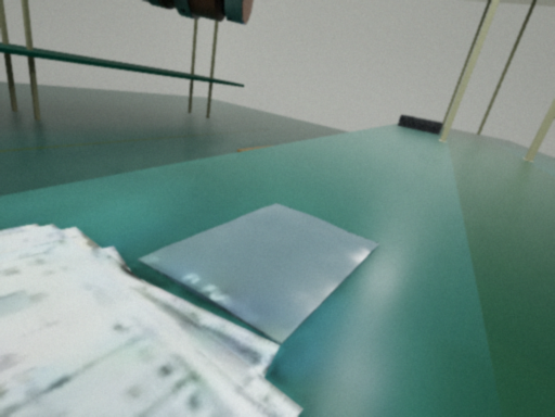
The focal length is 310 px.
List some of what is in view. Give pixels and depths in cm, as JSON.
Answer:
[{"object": "flat grey bag", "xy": [302, 267], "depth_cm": 26.4}]

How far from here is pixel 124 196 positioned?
1.126 ft

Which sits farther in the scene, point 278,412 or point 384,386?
point 384,386

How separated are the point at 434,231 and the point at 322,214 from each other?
157 millimetres

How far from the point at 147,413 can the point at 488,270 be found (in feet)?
1.159

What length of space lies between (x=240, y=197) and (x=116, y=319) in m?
0.247

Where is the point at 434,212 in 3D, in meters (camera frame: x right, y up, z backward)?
(0.255, -0.006, -0.500)

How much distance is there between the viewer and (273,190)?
1.489 feet

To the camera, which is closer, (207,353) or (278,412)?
(278,412)

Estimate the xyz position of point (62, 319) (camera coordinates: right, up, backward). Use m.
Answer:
(-0.118, -0.061, -0.168)

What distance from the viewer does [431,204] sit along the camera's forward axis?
0.539 m

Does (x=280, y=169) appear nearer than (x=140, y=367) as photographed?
No

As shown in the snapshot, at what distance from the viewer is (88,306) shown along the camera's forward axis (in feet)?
0.589

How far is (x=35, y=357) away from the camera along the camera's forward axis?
0.477 feet

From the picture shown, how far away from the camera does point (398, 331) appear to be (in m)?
0.219

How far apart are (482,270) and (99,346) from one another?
0.362m

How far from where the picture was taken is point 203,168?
1.604 feet

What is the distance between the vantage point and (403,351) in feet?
0.664
